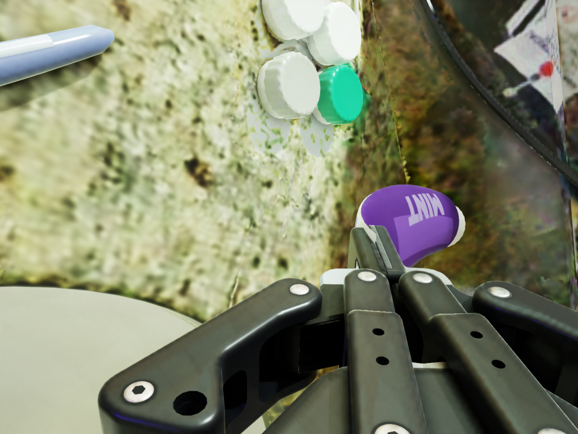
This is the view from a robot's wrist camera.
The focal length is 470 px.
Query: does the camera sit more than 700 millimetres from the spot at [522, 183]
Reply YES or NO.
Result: NO
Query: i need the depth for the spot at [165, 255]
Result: 202 millimetres
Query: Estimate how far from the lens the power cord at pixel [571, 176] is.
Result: 256 millimetres
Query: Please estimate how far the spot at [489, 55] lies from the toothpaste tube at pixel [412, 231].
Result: 133 millimetres
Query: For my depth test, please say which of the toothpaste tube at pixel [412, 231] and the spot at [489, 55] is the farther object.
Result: the spot at [489, 55]
